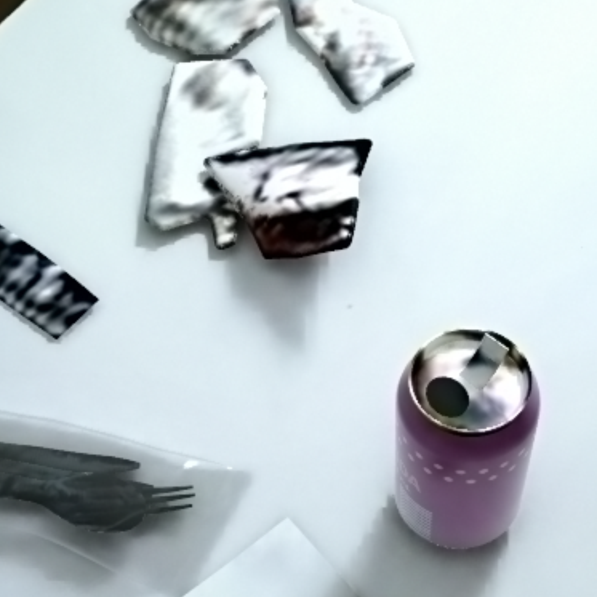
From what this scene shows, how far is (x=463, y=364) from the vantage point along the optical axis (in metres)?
0.572

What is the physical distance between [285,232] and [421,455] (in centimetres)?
21.0

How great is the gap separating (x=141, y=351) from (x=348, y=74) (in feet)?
0.781

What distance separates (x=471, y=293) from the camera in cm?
73.7

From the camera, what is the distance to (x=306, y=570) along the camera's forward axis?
2.111 ft

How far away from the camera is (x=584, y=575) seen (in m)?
0.635

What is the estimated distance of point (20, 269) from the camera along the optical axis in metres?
0.763

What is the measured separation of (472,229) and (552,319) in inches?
3.04

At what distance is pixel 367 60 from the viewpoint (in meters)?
0.840

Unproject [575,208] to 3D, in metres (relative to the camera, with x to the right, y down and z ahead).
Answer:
(0.165, -0.053, 0.767)

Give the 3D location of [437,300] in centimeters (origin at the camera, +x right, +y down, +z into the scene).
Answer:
(8.0, 0.1, 73.6)

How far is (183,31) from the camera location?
2.826ft

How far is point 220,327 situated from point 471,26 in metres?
0.282

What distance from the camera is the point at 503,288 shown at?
737 millimetres
